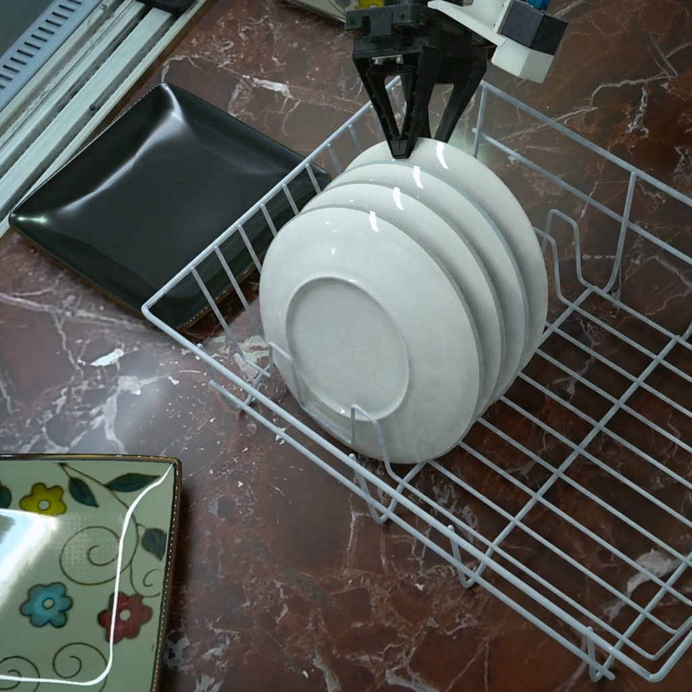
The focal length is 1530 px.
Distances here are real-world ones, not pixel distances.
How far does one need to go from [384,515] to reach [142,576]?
179 mm

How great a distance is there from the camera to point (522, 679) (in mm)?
1037

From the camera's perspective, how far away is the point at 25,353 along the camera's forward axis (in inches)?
48.05

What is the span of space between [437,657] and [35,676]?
0.907 ft

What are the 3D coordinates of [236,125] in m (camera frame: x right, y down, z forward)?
(-0.094, -0.190, 1.319)

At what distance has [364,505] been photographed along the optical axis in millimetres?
1122

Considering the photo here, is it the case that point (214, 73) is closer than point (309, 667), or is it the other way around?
point (309, 667)

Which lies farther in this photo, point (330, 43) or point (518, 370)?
point (330, 43)

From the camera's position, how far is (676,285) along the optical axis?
121.7cm

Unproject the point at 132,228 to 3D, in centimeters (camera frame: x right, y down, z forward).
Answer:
(-17.8, -9.8, 127.6)

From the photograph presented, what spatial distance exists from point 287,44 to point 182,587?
1.793 ft

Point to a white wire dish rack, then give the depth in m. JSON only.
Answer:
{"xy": [554, 608], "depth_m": 0.939}

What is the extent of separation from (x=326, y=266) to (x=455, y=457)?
185mm

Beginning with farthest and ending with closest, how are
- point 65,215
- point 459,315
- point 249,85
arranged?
point 249,85, point 65,215, point 459,315

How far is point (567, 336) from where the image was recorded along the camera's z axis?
3.816ft

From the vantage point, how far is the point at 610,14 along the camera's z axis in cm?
139.6

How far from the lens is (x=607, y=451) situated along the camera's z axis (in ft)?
3.720

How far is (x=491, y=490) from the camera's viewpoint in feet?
3.681
